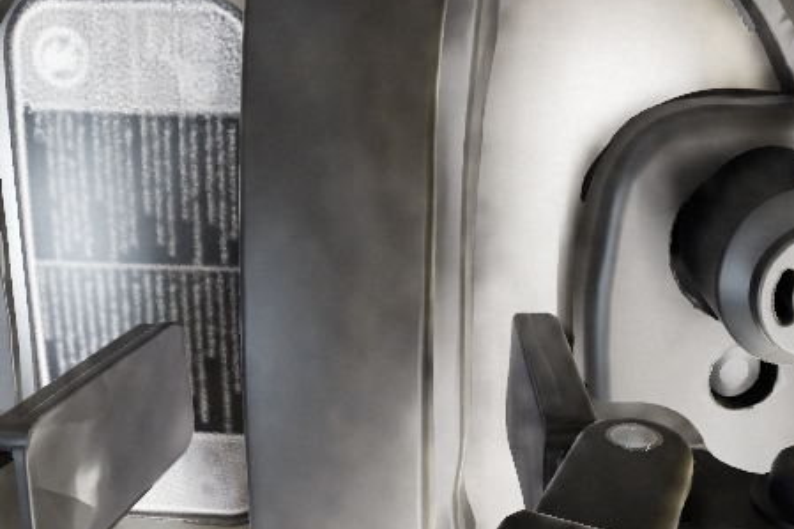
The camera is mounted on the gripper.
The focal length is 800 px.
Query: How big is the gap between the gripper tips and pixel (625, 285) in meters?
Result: ~0.052 m
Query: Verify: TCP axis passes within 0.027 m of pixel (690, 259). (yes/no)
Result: no
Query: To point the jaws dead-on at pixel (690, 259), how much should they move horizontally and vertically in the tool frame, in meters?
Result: right: 0.059 m, up: 0.014 m
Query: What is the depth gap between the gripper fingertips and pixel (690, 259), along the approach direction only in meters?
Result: ~0.014 m
